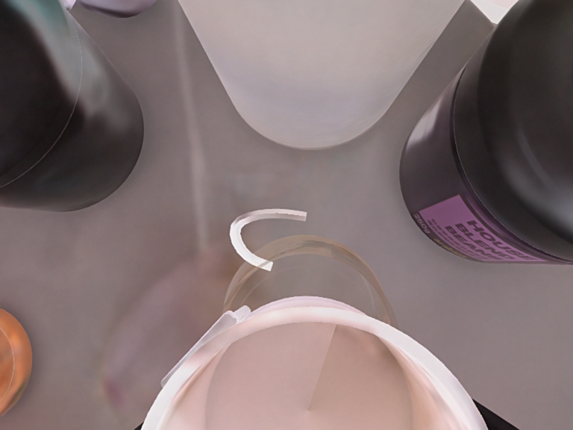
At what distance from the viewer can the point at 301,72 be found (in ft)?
0.438

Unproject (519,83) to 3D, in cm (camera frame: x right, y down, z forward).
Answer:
(7.3, -4.1, 11.7)

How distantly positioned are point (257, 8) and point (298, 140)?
12.1 centimetres

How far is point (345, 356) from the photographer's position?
0.108m

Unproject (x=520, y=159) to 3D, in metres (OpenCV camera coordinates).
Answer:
(0.074, -0.018, 0.118)

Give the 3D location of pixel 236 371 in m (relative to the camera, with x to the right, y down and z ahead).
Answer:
(-0.014, 0.045, 0.108)

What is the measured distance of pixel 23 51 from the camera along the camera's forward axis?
143 millimetres

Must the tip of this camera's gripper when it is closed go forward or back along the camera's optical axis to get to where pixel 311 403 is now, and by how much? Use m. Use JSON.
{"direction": "forward", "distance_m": 0.019}

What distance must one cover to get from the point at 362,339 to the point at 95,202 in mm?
198

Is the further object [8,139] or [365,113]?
[365,113]

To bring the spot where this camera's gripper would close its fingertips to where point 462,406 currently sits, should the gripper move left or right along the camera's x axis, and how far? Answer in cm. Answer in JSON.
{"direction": "right", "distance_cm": 2.5}

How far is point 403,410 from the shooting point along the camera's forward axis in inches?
4.12

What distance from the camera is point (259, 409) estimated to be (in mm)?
107

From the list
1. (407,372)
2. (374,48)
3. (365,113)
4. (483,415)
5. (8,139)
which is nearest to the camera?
(483,415)

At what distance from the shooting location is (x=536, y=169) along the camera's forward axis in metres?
0.115

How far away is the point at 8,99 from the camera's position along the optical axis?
0.142 m

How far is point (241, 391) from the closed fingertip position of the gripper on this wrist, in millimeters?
26

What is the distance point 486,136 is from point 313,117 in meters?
0.078

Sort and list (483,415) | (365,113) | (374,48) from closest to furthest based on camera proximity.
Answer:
(483,415)
(374,48)
(365,113)

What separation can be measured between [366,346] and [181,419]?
0.053 meters

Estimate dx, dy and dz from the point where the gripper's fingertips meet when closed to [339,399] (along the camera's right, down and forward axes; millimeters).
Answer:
(9, 3, 18)

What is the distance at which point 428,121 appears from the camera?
0.617ft

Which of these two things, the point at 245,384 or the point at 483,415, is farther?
the point at 245,384

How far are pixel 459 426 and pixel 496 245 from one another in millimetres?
113

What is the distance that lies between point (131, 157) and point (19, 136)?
3.38 inches

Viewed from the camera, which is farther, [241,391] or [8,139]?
[8,139]

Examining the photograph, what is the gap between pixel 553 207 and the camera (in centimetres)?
11.7
